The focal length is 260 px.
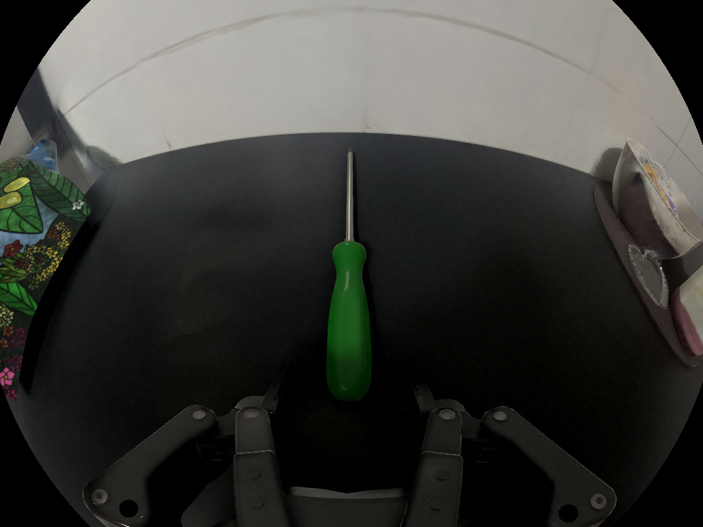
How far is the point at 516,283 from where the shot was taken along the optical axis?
0.178 meters

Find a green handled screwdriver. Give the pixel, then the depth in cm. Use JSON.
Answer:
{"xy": [344, 313], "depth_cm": 14.2}

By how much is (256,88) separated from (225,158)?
10.1cm

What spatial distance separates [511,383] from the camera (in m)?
0.134

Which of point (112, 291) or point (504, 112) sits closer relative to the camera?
point (112, 291)

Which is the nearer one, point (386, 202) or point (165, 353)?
point (165, 353)

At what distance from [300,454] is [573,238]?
32.2cm

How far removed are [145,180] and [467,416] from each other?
44.1 centimetres

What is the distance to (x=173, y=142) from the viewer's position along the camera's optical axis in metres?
0.312

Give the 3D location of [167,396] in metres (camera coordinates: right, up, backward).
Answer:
(-0.126, -0.092, -0.127)

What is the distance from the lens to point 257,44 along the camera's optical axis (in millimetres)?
209

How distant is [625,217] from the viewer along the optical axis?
0.207 metres

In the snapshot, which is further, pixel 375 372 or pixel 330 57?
pixel 330 57

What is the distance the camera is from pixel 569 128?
9.83 inches

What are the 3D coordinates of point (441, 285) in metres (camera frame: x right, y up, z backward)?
(0.066, -0.016, -0.179)

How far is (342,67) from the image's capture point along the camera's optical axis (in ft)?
0.786

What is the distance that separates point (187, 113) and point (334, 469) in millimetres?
439

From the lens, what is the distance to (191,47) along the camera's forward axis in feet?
0.637
